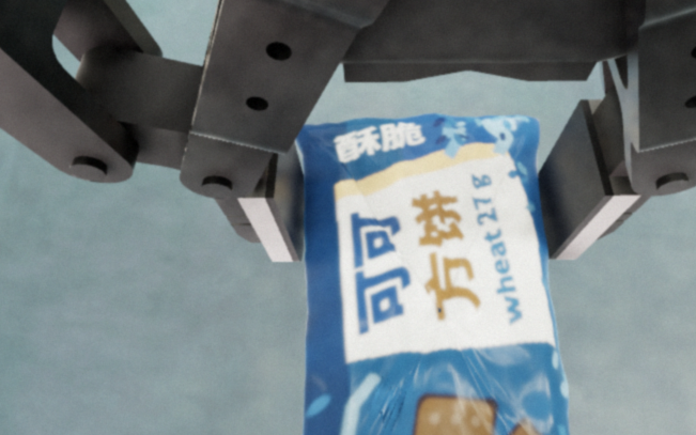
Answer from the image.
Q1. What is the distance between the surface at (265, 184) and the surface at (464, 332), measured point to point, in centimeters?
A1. 4.9 centimeters

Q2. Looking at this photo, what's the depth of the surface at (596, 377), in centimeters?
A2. 21.4 centimeters

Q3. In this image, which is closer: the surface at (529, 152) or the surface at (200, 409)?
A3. the surface at (529, 152)

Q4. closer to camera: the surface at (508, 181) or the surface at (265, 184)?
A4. the surface at (265, 184)

